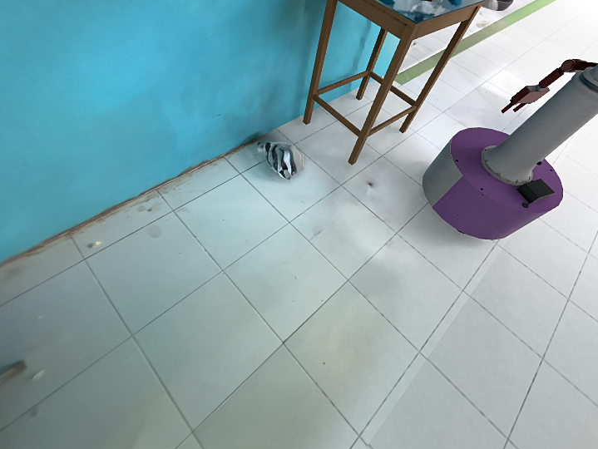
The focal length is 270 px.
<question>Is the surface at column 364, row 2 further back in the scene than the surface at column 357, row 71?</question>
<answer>no</answer>
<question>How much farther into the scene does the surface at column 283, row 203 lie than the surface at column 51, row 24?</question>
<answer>71.9 centimetres</answer>
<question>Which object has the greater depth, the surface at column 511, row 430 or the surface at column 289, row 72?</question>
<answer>the surface at column 289, row 72</answer>
